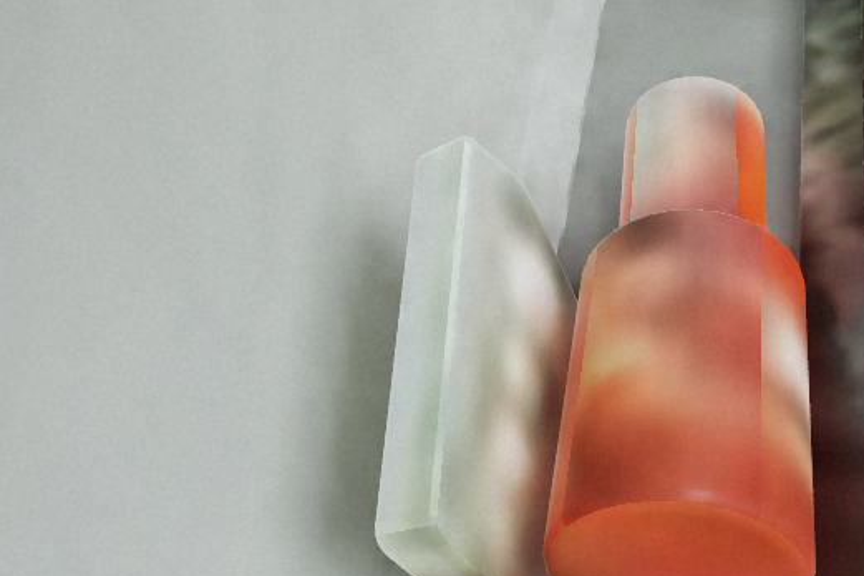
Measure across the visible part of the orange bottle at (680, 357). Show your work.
Physical size ~ 2.9 cm
Edge pixels: (570, 357), (807, 357)
Size in pixels = 807 - 570 = 237 px
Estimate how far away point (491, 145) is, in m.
0.221
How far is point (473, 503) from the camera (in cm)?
13.9
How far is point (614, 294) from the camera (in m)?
0.158
